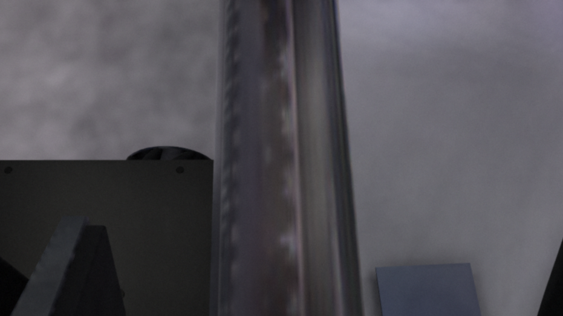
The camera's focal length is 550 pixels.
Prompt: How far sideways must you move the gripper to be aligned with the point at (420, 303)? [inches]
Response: Roughly 0.9 in to the right for the point at (420, 303).

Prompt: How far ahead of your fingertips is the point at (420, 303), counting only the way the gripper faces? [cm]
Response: Still 1.4 cm.

